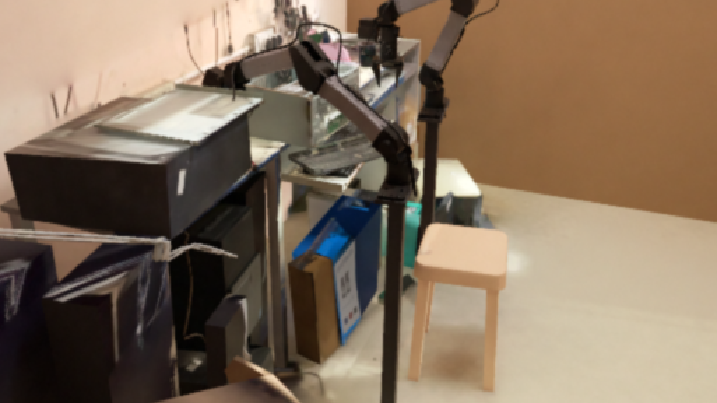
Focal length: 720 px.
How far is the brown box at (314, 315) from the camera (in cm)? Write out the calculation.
Real size ≈ 39.2 cm
Edges: (308, 250), (320, 365)
Apparent size = √((320 − 308)² + (365 − 250)²) = 116 px
Distance from the camera = focal length × real size / apparent size = 720 × 39.2 / 116 = 243.3 cm
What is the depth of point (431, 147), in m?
2.459
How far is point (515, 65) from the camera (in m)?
3.421
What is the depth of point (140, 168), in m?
1.576
